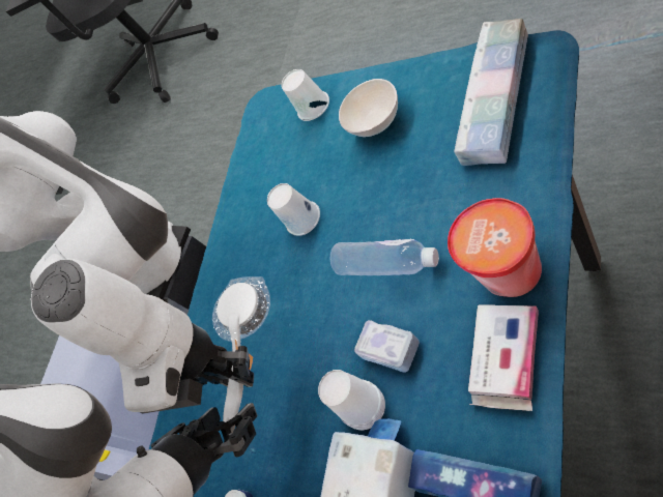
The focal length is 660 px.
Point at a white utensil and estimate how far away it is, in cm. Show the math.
Position in the image: (232, 320)
Edges: (216, 332), (265, 283)
Size in the image = sqrt((265 - 216)^2 + (332 - 283)^2) = 69 px
True size ≈ 10.4 cm
Distance = focal length * true size / size in the image = 660 * 10.4 / 69 = 99.5 cm
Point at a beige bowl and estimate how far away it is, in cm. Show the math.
Position in the image: (364, 117)
Edges: (347, 130), (393, 84)
Size in the image = sqrt((393 - 347)^2 + (130 - 84)^2) = 65 px
True size ≈ 12.0 cm
Distance = focal length * true size / size in the image = 660 * 12.0 / 65 = 121.8 cm
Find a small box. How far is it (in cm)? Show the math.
Position in the image: (385, 345)
Edges: (359, 336), (415, 354)
Size in the image = sqrt((415 - 359)^2 + (354 - 336)^2) = 59 px
True size ≈ 9.2 cm
Distance = focal length * true size / size in the image = 660 * 9.2 / 59 = 102.9 cm
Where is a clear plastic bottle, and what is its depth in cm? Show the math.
Position in the image: (354, 256)
Edges: (376, 241), (378, 275)
Size in the image = sqrt((378 - 376)^2 + (275 - 241)^2) = 34 px
True size ≈ 5.5 cm
Distance = focal length * true size / size in the image = 660 * 5.5 / 34 = 106.8 cm
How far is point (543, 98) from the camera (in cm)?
111.0
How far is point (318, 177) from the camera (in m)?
1.276
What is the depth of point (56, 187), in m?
1.134
